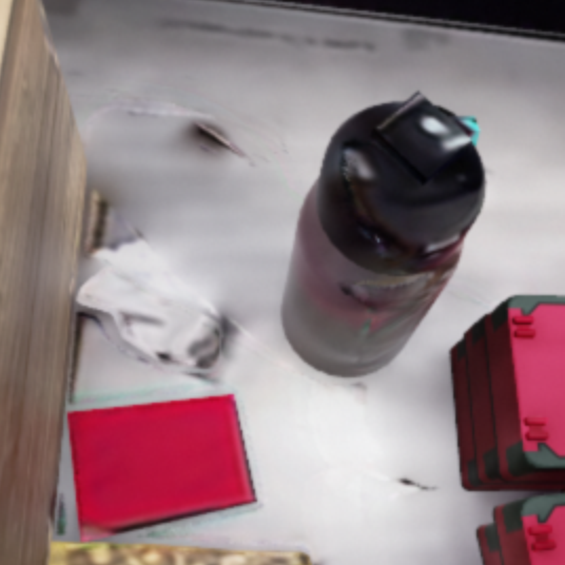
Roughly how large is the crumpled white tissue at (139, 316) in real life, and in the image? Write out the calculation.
Physical size ≈ 10.5 cm
Opposite edges: (82, 286), (218, 357)
Size in the image = √((218 − 82)² + (357 − 286)²) = 153 px
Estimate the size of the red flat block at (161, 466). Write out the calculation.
Physical size ≈ 11.3 cm
Opposite edges: (73, 477), (248, 457)
Size in the image = √((248 − 73)² + (477 − 457)²) = 176 px
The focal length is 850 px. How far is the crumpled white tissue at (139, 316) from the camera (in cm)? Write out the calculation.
Depth = focal length × physical size / size in the image = 850 × 10.5 / 153 = 58.3 cm
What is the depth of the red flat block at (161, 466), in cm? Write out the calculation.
Depth = focal length × physical size / size in the image = 850 × 11.3 / 176 = 54.6 cm
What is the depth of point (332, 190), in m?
0.418
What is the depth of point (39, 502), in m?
0.493
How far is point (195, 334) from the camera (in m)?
0.586
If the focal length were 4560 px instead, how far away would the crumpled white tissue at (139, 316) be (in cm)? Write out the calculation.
Depth = focal length × physical size / size in the image = 4560 × 10.5 / 153 = 312.9 cm
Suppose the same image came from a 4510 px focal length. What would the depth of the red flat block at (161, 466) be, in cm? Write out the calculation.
Depth = focal length × physical size / size in the image = 4510 × 11.3 / 176 = 289.6 cm
